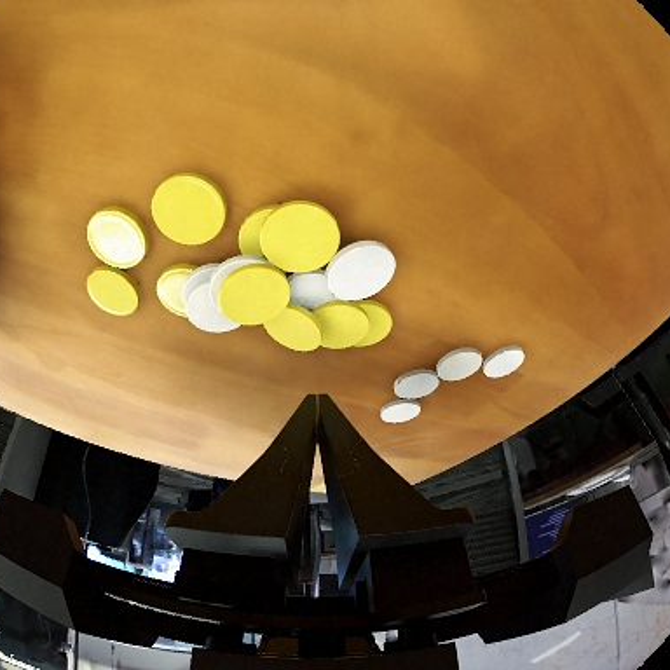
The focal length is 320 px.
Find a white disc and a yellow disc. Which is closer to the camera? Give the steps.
White disc: at (208, 313), depth ≈ 12.9 cm
Yellow disc: at (299, 229), depth ≈ 10.6 cm
Compare the depths: 10.6 < 12.9
Answer: yellow disc
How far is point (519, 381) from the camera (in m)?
0.20
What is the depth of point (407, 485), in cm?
7.0
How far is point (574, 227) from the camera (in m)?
0.11
